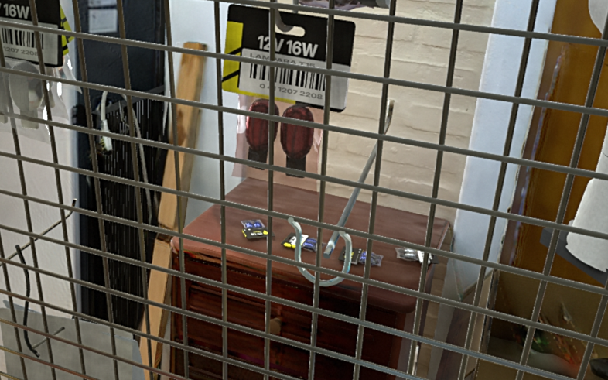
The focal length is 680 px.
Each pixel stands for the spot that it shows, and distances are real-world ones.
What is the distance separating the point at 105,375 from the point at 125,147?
121.8 centimetres

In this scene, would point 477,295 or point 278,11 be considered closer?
point 278,11

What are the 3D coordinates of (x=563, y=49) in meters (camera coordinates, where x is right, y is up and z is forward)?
(0.509, 0.277, 1.338)

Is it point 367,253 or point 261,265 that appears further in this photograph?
point 261,265

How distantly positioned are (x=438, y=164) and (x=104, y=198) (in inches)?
55.03

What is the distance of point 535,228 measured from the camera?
1.48 meters

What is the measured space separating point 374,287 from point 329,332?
0.399ft

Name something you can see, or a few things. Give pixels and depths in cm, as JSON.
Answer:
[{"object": "long peg hook", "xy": [333, 237], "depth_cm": 34.2}]

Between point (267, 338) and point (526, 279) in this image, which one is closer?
point (267, 338)

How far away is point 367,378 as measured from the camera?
4.094 ft

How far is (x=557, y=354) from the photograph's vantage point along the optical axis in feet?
4.97

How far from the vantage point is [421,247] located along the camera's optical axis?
0.29m

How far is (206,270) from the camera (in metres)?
1.29

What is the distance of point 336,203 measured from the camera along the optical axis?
5.044ft

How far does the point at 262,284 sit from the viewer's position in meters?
1.26

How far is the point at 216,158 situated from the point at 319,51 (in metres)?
0.07

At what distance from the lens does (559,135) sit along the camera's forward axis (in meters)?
1.40

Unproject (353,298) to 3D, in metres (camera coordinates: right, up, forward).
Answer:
(0.087, -0.190, 1.195)
